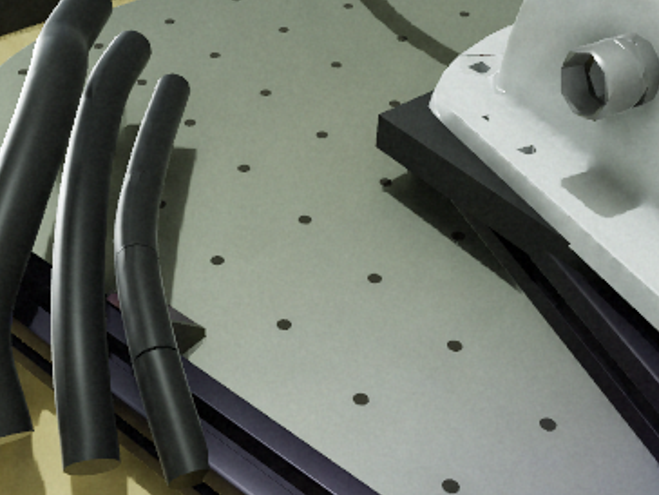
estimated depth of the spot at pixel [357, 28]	20 inches
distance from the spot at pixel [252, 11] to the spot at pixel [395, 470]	11 inches
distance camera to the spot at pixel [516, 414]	13 inches
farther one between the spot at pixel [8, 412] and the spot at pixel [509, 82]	the spot at pixel [509, 82]
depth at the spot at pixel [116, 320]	12 inches
